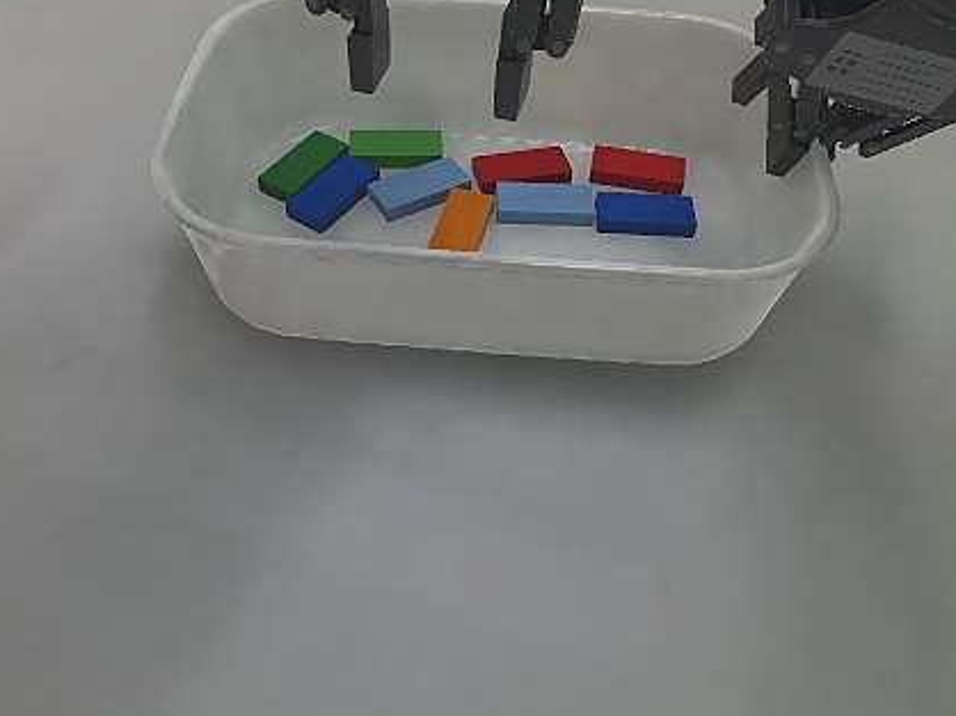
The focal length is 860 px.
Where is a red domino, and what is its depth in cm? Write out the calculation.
Position in the image: (668, 168)
Edge pixels: (590, 163), (685, 177)
Size in the image = √((685 − 590)² + (177 − 163)²) = 96 px
True size ≈ 4.3 cm
Distance = focal length × true size / size in the image = 860 × 4.3 / 96 = 38.5 cm
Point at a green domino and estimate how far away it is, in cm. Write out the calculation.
Position in the image: (399, 147)
Edge pixels: (349, 149), (443, 149)
Size in the image = 443 − 349 = 94 px
True size ≈ 4.3 cm
Distance = focal length × true size / size in the image = 860 × 4.3 / 94 = 39.3 cm
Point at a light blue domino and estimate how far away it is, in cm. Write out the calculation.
Position in the image: (419, 186)
Edge pixels: (373, 205), (464, 172)
Size in the image = √((464 − 373)² + (205 − 172)²) = 97 px
True size ≈ 4.4 cm
Distance = focal length × true size / size in the image = 860 × 4.4 / 97 = 39.0 cm
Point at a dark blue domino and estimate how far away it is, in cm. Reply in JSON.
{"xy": [325, 191], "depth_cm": 37.1}
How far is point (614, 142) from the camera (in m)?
0.408
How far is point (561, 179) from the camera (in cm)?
38.8
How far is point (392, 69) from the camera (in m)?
0.392
